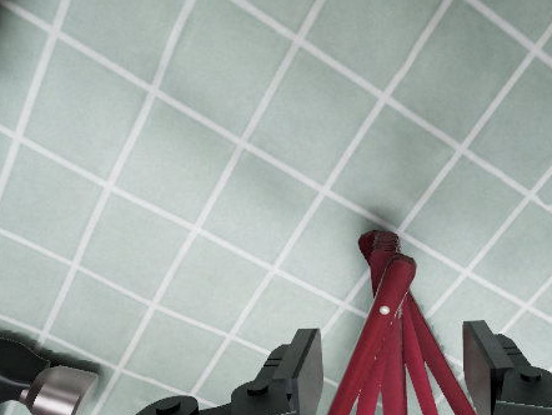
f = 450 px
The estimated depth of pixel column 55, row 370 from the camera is 25.3 cm.
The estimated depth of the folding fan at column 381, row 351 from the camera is 19.6 cm.
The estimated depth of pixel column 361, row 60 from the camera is 16.9 cm.
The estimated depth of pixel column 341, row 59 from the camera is 17.1 cm.
